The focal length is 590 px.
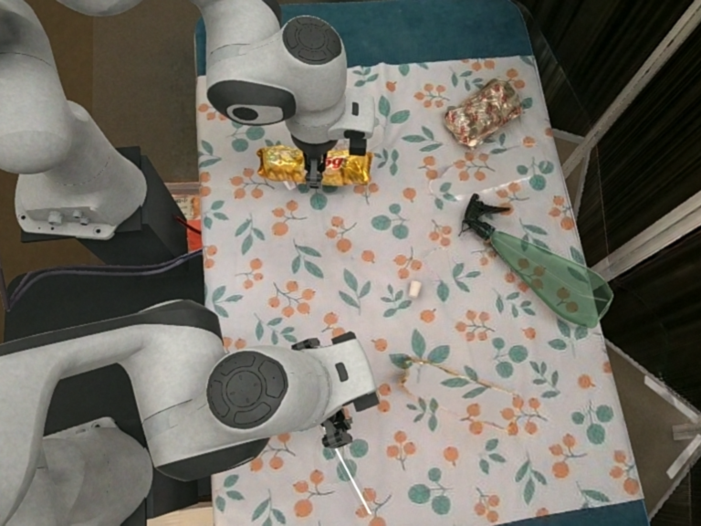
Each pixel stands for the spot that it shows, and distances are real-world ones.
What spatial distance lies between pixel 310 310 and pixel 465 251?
12.13 inches

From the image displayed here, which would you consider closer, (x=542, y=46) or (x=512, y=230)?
(x=512, y=230)

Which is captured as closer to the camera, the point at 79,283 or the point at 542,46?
the point at 542,46

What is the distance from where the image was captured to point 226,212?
43.67 inches

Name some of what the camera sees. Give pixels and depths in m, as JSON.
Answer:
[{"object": "shiny snack packet", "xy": [496, 99], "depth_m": 1.160}, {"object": "green spray bottle", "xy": [593, 294], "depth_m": 0.980}, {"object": "glass tube", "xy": [345, 462], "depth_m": 0.955}]

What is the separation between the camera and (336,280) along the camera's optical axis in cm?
107.2

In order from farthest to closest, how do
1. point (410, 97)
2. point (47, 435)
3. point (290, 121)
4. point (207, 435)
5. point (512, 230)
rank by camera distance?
point (410, 97) > point (512, 230) > point (47, 435) > point (290, 121) > point (207, 435)

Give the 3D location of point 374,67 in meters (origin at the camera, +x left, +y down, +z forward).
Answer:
(-0.051, -0.404, 1.217)

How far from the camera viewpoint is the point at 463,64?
1225 mm

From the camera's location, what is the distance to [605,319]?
1444 millimetres

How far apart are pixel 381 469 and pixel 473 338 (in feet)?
0.903

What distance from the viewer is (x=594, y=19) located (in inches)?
51.95

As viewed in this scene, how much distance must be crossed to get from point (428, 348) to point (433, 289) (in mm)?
108

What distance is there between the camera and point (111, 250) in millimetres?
1206

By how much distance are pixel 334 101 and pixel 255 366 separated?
390mm

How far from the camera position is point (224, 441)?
55.5 centimetres

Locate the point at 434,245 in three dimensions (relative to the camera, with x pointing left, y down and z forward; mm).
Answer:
(-157, -33, 1098)

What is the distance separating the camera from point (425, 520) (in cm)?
95.0
